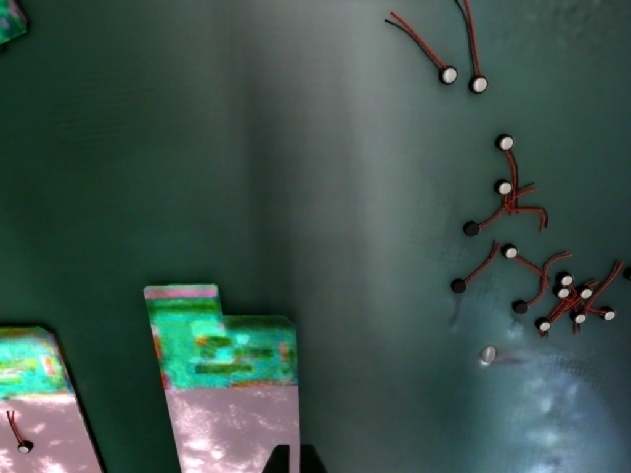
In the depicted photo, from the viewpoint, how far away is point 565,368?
0.14m

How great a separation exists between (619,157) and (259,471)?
14.0 centimetres

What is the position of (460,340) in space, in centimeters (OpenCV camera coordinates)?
(4.2, 3.0, 12.9)

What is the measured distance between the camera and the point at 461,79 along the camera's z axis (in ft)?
0.32

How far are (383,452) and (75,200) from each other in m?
0.12

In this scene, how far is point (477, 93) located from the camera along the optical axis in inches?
3.79

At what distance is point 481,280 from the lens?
12.0 centimetres

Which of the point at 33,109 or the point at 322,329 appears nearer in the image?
the point at 33,109

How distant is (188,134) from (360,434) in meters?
0.11

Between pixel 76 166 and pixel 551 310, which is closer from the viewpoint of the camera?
pixel 76 166

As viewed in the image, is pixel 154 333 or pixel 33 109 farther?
pixel 154 333

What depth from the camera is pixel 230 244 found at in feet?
0.37

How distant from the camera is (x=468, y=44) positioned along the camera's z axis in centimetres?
9.4

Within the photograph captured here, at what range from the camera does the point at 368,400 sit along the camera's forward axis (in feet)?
0.45

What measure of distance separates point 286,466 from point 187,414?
0.189 ft

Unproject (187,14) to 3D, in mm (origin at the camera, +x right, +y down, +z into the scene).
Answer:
(-26, -45, 90)

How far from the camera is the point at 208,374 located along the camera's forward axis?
0.416ft
